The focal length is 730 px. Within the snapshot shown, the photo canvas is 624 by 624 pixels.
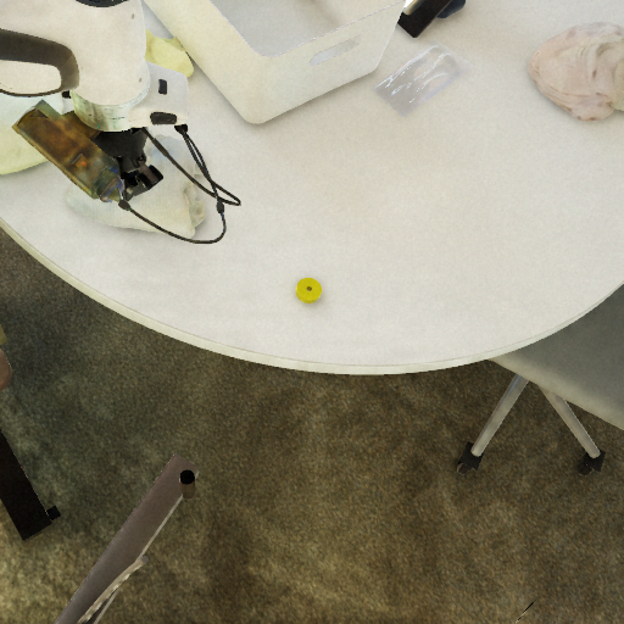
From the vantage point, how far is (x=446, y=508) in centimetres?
167.1

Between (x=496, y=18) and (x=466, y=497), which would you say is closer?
(x=496, y=18)

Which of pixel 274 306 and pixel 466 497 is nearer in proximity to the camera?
pixel 274 306

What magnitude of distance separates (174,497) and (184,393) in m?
1.210

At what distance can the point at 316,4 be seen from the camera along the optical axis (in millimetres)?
1293

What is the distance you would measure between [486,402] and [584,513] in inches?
13.35

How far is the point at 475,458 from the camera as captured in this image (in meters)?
1.674

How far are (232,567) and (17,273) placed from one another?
0.855 metres

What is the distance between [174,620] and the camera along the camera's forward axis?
147.0 cm

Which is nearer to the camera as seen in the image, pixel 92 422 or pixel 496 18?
pixel 496 18

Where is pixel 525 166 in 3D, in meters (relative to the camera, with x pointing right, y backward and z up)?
(0.355, -1.209, 0.242)

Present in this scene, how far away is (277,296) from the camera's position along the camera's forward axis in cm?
101.9

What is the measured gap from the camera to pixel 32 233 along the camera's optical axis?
39.23 inches

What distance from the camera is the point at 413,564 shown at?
160.2cm

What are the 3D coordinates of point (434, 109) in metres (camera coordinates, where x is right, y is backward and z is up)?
(0.207, -1.231, 0.343)

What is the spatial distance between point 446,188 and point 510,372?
0.837 meters

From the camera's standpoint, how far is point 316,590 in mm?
1543

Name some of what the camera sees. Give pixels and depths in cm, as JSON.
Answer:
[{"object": "pink cloth", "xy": [591, 92], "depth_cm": 125.2}, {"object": "clear plastic sheet", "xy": [411, 76], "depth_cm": 124.2}, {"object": "small yellow disc", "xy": [305, 296], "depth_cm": 101.3}]
